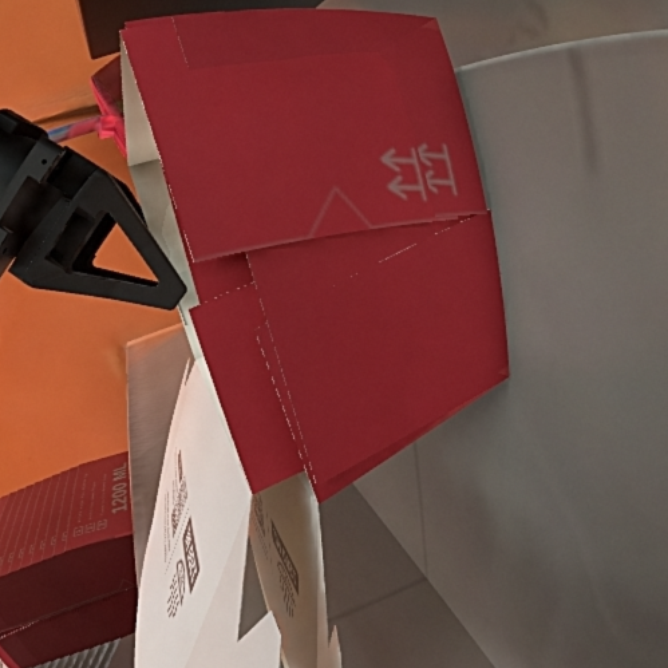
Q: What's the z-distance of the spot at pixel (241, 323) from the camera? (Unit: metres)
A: 0.113 m
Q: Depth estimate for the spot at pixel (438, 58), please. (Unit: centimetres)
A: 12.2 cm
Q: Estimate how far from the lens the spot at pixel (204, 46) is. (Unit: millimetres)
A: 99 mm
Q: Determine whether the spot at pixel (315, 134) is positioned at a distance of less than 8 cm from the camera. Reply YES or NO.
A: NO
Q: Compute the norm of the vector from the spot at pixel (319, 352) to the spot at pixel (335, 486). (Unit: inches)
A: 1.5 in
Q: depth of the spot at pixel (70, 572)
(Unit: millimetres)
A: 364 mm
